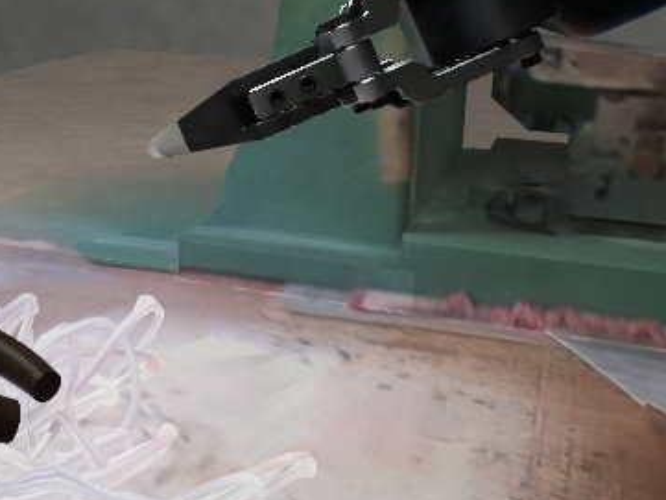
What is the depth value of the point at (43, 392)? Use inches. Answer: ~13.3 inches
Please tell me the depth of the point at (296, 120) as seen from the camera. Use inches. Answer: ~12.4 inches
Depth reading at the point at (626, 8)? Use inches. Answer: ~13.1 inches
I'd like the distance from the camera to the point at (524, 35). Use inches. Answer: ~12.0 inches
Q: distance between the point at (43, 392) and the point at (528, 47)? Use inches. Answer: ~7.2 inches
Can you tell how far the point at (528, 47) is from the camera? Use inches. Answer: ~12.0 inches
I want to know how far the point at (451, 80) is from the camera. Use inches. Answer: ~12.0 inches
Is the point at (532, 63) more distant from the camera than 30 inches? Reply YES or NO. Answer: NO
